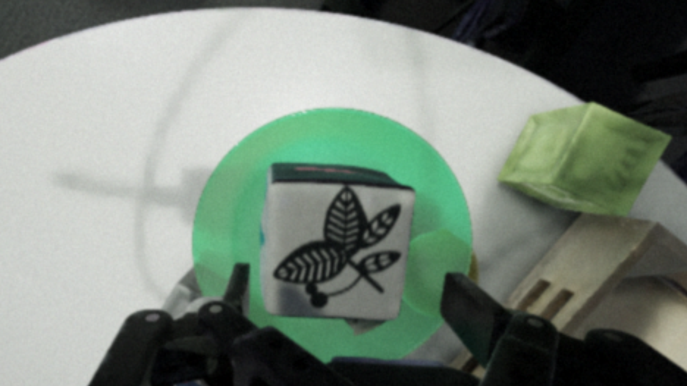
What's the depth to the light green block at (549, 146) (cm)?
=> 26.3 cm
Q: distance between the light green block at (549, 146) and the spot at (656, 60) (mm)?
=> 293 mm
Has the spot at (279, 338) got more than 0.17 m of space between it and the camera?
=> No
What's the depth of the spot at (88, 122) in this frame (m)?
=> 0.229 m
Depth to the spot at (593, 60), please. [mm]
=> 1143 mm
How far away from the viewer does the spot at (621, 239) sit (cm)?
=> 27.1 cm
